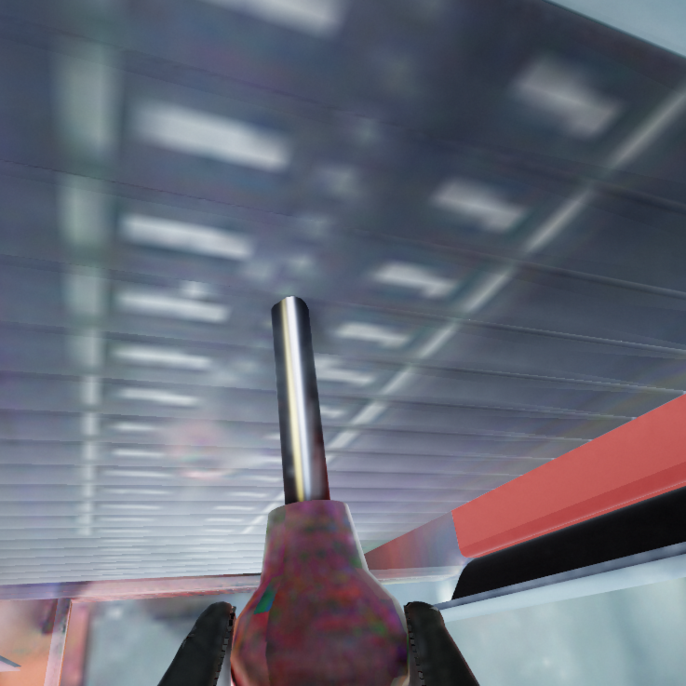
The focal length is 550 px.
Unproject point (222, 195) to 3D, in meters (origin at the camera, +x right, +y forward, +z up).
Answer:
(-0.019, 0.087, 0.023)

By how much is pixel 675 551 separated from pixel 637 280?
0.06 m

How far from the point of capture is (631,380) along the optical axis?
6.67 inches

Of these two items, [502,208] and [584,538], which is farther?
[584,538]

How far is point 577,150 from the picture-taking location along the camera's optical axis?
0.288 feet

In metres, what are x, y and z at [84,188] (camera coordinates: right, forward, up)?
(-0.039, 0.083, 0.023)

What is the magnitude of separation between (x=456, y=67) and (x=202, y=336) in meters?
0.07

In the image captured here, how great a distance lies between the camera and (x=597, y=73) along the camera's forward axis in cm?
7.6

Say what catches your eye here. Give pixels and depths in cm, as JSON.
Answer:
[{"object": "selector pin", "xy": [310, 647], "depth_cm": 7.2}]

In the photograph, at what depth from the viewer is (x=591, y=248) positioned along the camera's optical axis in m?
0.11

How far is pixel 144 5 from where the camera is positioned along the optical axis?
0.06 metres

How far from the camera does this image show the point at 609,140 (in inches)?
3.41

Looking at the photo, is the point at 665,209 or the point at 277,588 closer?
the point at 277,588

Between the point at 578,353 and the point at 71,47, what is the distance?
133mm

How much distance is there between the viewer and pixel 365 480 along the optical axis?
0.759 feet

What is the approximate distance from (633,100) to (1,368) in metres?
0.13

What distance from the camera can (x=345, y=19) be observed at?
0.07 meters

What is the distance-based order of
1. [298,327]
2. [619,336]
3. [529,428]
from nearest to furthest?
[298,327]
[619,336]
[529,428]
